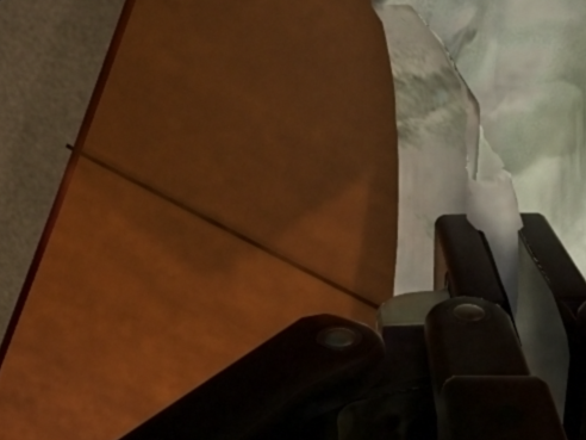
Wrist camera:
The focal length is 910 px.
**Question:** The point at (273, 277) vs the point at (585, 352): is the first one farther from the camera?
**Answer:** yes

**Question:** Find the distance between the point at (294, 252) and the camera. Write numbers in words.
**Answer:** two hundred fifty-seven millimetres

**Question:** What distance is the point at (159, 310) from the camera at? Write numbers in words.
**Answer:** two hundred seventy-seven millimetres

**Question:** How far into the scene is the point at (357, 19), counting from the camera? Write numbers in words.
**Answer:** two hundred twenty-eight millimetres

